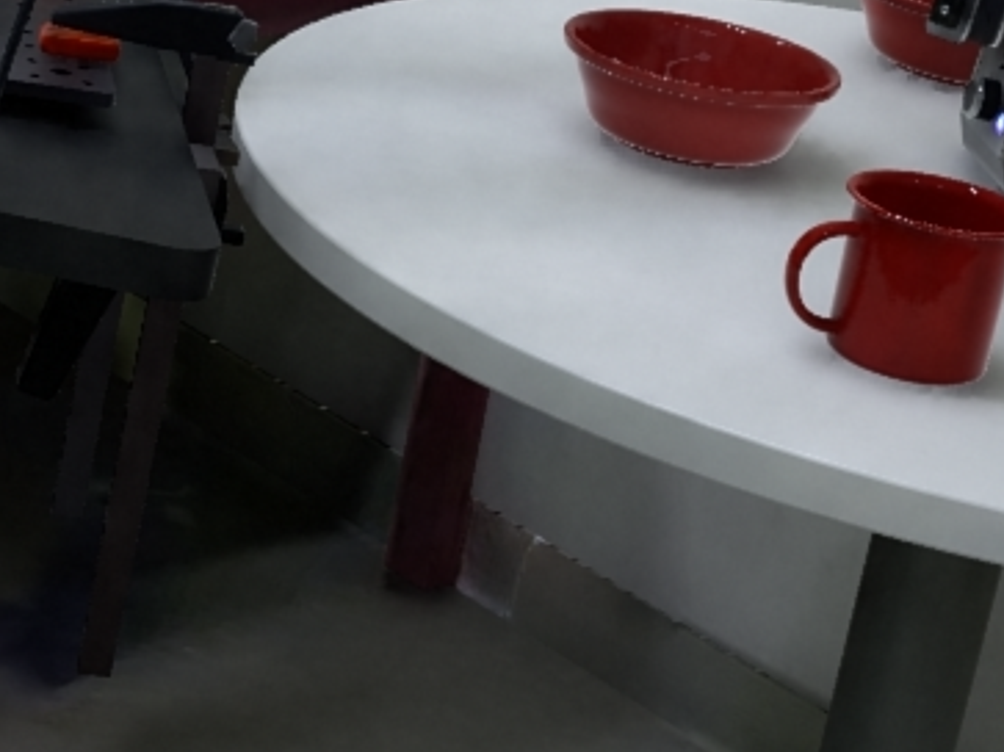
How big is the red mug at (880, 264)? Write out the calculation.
Actual size ≈ 10.2 cm
Edge pixels: (799, 238), (1001, 304)
Size in the image = √((1001 - 799)² + (304 - 238)²) = 213 px
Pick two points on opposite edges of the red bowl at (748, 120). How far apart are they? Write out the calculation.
Actual size ≈ 13.7 cm
Edge pixels: (578, 71), (815, 111)
Size in the image = √((815 - 578)² + (111 - 71)²) = 240 px
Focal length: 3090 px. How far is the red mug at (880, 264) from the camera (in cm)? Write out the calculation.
Depth = focal length · actual size / size in the image = 3090 · 10.2 / 213 = 148.0 cm
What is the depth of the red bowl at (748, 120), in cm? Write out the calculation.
Depth = focal length · actual size / size in the image = 3090 · 13.7 / 240 = 176.4 cm
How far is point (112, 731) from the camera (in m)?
2.579
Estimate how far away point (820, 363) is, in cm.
149.5
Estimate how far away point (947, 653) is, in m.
1.840
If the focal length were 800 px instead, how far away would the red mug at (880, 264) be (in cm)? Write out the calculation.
Depth = focal length · actual size / size in the image = 800 · 10.2 / 213 = 38.3 cm
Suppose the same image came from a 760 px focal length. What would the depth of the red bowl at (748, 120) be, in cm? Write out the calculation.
Depth = focal length · actual size / size in the image = 760 · 13.7 / 240 = 43.4 cm
